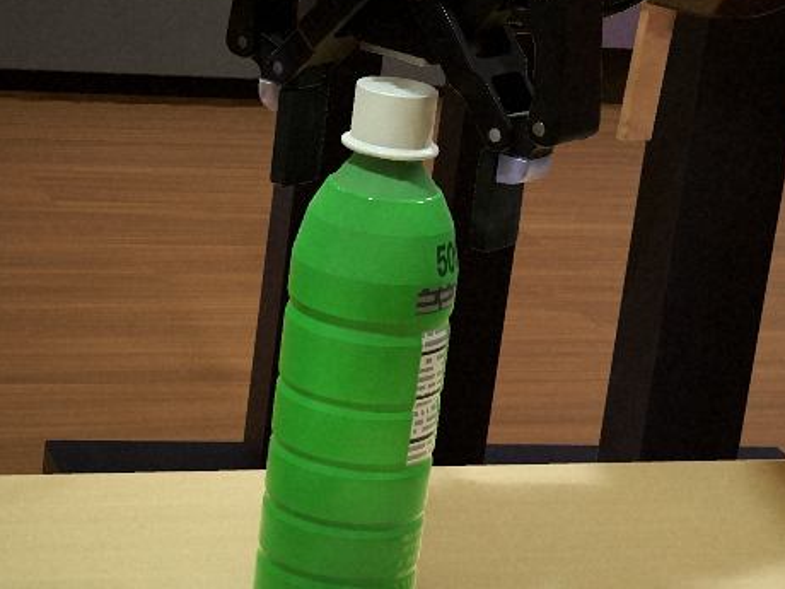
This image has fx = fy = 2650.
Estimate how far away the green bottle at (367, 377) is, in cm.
98.6
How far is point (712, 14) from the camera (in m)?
1.311
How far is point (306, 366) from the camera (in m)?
0.967
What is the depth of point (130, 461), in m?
2.144
